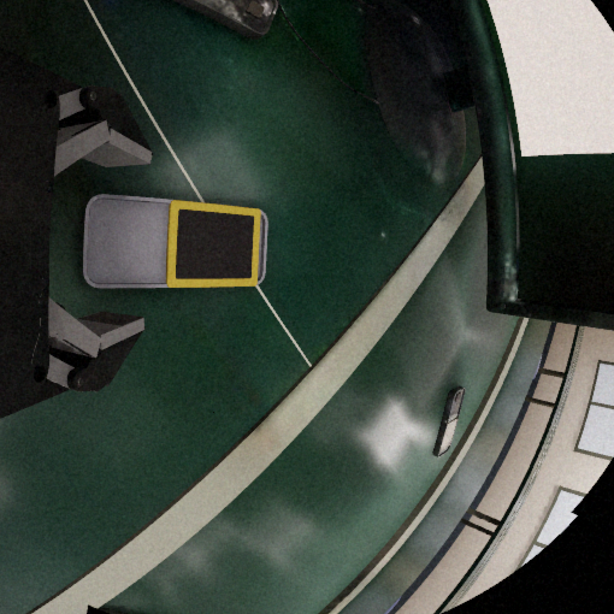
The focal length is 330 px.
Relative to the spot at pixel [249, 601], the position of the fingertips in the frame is higher.
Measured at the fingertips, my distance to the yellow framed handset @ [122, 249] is 15 mm.
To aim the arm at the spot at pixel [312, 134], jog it 91 mm to the right and 87 mm up.
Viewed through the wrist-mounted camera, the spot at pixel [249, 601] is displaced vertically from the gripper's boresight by 406 mm down.
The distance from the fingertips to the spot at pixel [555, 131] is 336 mm.
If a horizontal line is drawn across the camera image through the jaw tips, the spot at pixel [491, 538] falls below it.
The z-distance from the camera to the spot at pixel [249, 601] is 243 mm.
